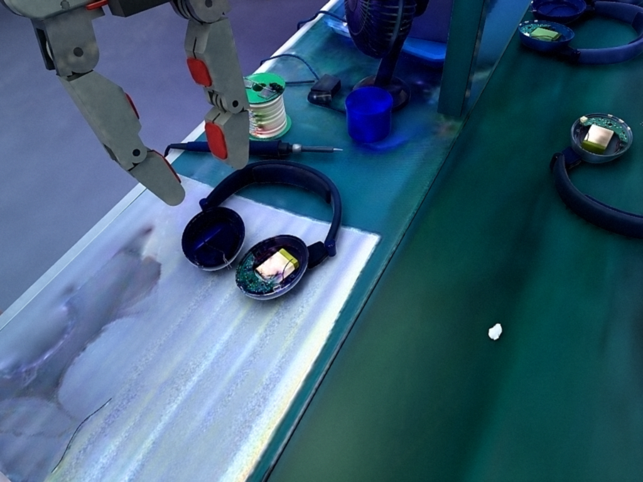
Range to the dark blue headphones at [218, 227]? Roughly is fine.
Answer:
53 centimeters
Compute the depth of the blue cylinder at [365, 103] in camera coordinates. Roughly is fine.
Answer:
59 centimeters
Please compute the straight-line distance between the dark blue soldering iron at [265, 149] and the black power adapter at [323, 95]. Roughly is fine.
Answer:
13 centimeters
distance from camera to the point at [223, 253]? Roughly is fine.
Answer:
50 centimeters
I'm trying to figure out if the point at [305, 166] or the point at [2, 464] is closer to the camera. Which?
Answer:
the point at [2, 464]
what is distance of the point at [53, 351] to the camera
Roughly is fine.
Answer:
46 centimeters
